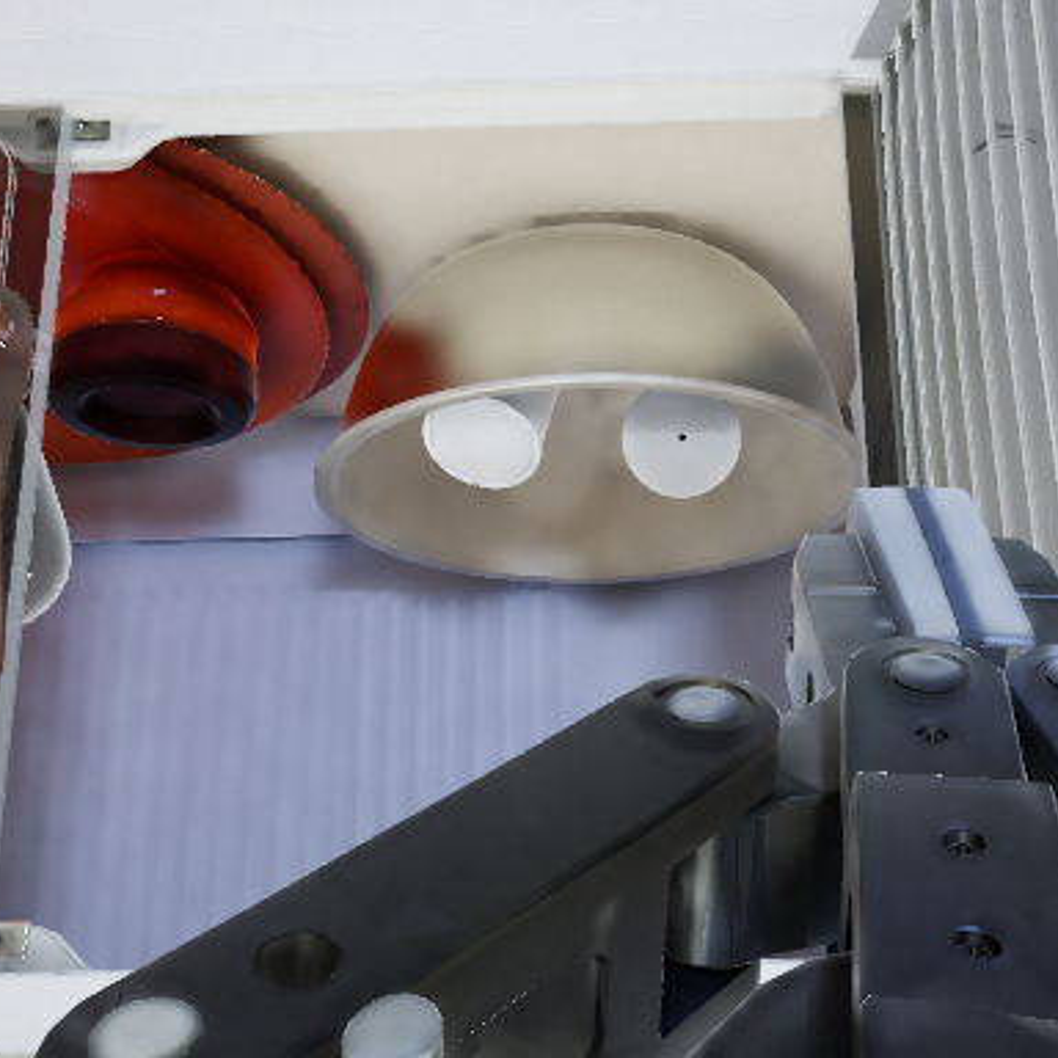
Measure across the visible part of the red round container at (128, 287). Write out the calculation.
Real size ≈ 5.5 cm
Opposite edges: (68, 293), (247, 315)
Size in pixels = √((247 - 68)² + (315 - 293)²) = 180 px
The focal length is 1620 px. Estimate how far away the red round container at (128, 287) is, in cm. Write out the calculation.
Distance = focal length · real size / size in pixels = 1620 · 5.5 / 180 = 49.5 cm
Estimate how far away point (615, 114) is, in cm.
39.5
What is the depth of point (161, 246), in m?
0.50
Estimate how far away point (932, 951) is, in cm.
8.6
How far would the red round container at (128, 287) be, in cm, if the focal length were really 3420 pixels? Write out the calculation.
Distance = focal length · real size / size in pixels = 3420 · 5.5 / 180 = 104.5 cm
